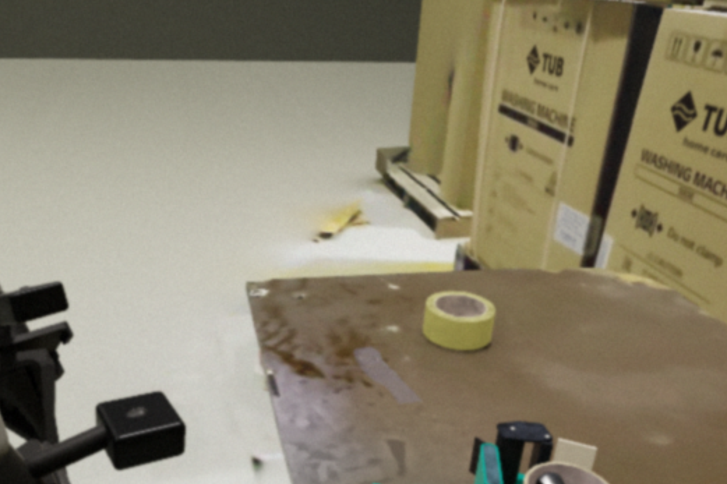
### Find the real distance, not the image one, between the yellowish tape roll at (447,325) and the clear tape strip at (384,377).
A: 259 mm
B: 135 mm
B

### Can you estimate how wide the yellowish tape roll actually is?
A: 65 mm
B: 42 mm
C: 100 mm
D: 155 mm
C

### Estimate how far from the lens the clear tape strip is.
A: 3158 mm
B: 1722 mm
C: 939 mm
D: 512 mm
C

